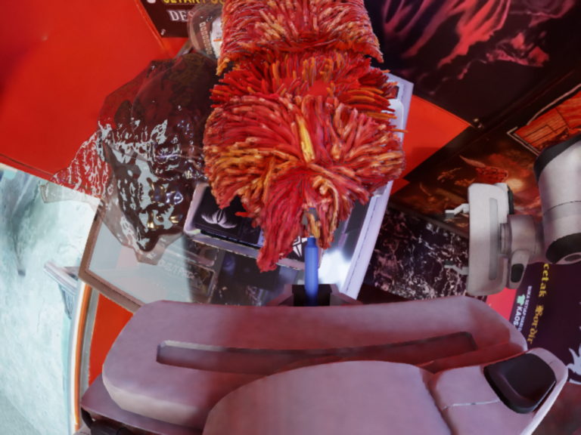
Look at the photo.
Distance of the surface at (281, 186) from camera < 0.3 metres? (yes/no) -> yes
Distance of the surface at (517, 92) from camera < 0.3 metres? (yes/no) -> no
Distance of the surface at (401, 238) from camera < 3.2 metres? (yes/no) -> yes
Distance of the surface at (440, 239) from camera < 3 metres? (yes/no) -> yes
